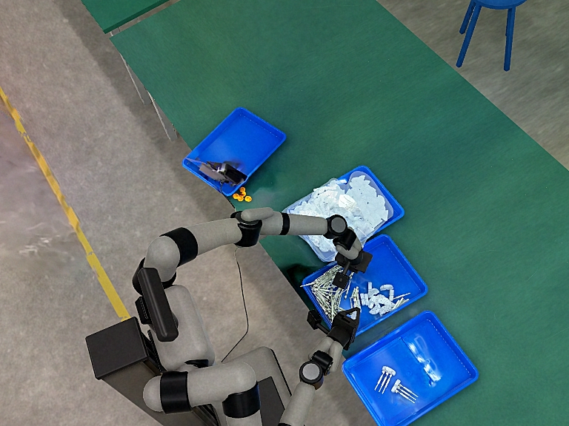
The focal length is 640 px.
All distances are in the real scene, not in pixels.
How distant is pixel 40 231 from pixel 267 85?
1.406 meters

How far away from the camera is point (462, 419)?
182.4cm

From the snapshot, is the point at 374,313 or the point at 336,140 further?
the point at 336,140

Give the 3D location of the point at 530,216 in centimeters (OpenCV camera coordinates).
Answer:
(80.7, 1.1, 211.5)

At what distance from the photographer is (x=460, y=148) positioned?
7.462ft

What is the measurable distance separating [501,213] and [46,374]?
197.5cm

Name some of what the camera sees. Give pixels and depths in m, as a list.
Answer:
- blue tray (414, 364): 1.913 m

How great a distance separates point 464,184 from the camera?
7.219 ft

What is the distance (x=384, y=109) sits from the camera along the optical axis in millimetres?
2394

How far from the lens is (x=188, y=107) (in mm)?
2500

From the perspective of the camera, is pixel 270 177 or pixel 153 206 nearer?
pixel 270 177

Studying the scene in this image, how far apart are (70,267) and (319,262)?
1433 mm

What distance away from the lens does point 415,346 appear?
1.939 m

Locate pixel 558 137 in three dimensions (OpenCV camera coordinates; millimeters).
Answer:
(1308, -363, 3077)

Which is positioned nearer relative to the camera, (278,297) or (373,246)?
(373,246)

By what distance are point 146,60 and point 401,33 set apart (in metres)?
1.045

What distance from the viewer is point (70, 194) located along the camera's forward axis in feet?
10.554

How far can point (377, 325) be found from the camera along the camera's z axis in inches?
78.24
